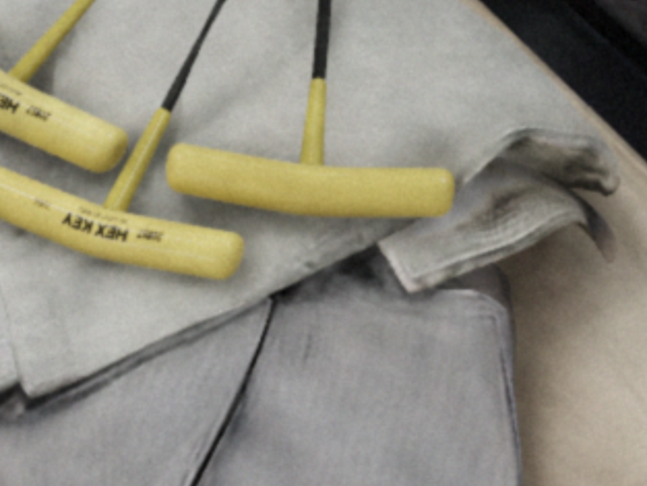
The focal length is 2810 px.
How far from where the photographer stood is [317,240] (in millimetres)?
774

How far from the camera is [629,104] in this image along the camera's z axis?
3.340 ft

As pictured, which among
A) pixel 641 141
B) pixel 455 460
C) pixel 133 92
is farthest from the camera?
pixel 641 141

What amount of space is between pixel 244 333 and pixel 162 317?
0.075 ft

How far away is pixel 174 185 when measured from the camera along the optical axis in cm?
77.1

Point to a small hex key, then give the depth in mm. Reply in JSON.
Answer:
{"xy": [63, 139], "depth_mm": 789}

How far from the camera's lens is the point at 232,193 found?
2.524ft

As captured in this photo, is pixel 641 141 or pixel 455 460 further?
pixel 641 141

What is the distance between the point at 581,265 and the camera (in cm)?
82.6

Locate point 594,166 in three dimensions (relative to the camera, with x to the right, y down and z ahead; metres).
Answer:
(0.078, -0.022, 0.807)

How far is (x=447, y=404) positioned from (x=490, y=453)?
0.70 inches

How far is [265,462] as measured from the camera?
29.27 inches

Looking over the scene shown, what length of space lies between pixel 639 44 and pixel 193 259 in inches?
12.03

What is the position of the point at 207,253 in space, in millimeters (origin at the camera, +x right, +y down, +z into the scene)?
(-31, 3, 763)

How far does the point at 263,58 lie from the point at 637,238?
0.407 ft

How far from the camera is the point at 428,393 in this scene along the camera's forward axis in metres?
0.76

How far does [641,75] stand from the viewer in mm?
1027

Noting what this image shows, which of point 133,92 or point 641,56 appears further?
point 641,56
